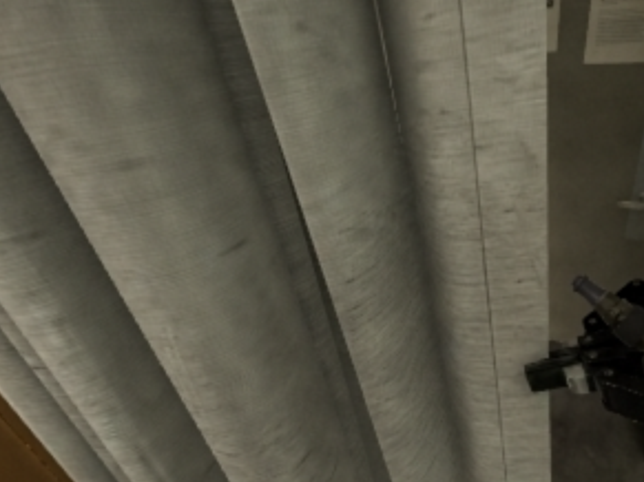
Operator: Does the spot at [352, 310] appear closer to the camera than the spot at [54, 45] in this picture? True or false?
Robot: False.
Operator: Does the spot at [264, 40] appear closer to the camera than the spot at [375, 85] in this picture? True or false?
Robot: True.
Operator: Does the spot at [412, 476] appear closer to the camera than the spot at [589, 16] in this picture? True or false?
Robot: True.
